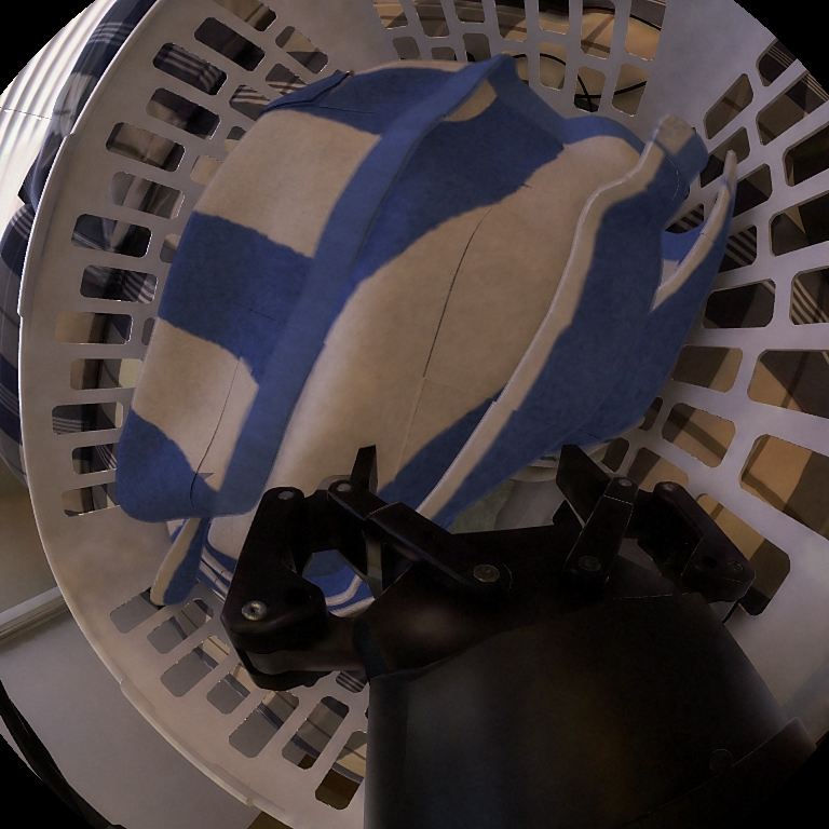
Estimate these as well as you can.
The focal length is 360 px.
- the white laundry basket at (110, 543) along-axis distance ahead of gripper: 1.2 cm
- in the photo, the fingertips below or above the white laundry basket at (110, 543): above
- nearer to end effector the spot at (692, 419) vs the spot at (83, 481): the spot at (692, 419)
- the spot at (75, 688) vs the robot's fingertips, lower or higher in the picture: lower
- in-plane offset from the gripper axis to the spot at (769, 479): right 27.8 cm / down 4.4 cm
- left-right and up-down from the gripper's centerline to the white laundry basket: left 28.0 cm / down 9.8 cm
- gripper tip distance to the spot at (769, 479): 28.2 cm
